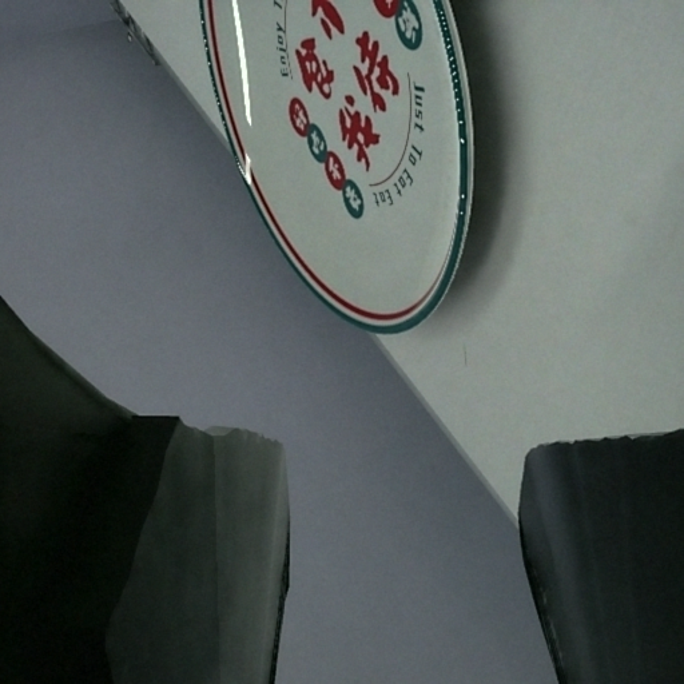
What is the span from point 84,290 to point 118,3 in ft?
0.846

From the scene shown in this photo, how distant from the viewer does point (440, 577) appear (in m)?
0.391

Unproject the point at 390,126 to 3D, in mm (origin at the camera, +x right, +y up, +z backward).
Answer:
(19, 83, -310)

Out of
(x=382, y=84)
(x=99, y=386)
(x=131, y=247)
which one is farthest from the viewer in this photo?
(x=131, y=247)

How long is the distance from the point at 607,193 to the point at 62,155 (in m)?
0.406

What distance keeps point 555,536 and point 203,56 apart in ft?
1.415

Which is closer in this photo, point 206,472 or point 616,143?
point 206,472

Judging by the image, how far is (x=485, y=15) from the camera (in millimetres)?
251

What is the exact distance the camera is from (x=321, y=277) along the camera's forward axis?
38.4 cm

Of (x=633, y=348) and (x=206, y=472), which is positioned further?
(x=633, y=348)

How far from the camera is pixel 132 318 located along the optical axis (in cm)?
46.1

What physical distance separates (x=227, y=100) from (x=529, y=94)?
197 mm

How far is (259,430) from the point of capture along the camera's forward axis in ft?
1.403

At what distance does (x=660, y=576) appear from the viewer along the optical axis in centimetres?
6.3

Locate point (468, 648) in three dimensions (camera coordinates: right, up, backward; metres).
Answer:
(0.058, -0.141, -0.371)

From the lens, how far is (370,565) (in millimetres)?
390

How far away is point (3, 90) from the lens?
565 millimetres
